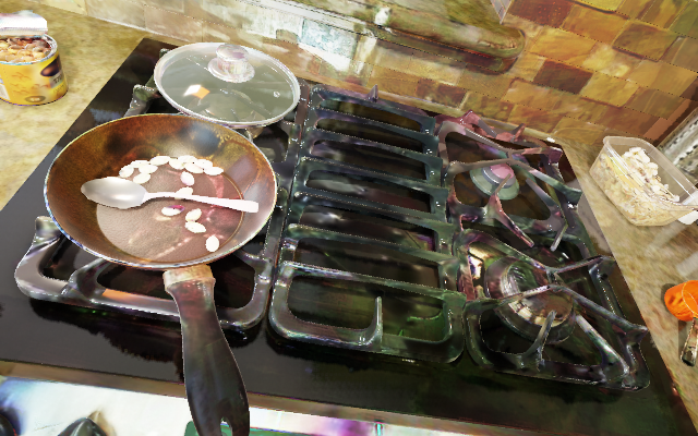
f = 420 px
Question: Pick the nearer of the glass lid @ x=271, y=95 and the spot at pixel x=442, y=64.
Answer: The glass lid @ x=271, y=95

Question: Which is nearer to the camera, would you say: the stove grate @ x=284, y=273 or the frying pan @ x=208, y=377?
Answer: The frying pan

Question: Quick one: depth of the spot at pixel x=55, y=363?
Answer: 36 centimeters

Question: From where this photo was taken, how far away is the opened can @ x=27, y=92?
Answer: 53 centimeters

